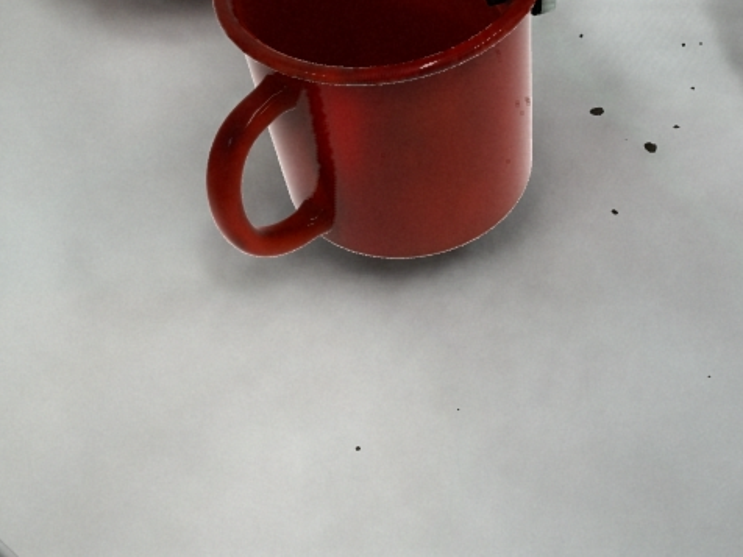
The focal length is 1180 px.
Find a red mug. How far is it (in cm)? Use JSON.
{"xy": [406, 49], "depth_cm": 39.7}
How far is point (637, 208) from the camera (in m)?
0.383
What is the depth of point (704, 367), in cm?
34.2
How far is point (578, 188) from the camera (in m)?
0.390
